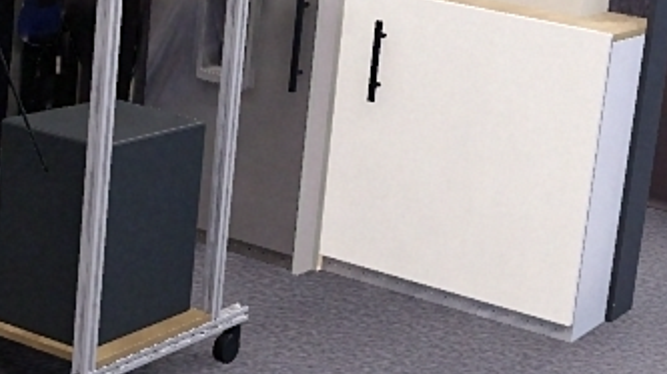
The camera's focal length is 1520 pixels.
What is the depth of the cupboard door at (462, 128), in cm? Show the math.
Actual size ≈ 45.6 cm
Endpoints: (440, 289), (480, 8)
Size in pixels = √((480 − 440)² + (289 − 8)²) = 284 px
Depth = focal length × actual size / size in pixels = 1520 × 45.6 / 284 = 244.1 cm
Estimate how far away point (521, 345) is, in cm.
230.5
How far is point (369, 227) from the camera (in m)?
2.464
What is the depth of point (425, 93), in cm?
238.4
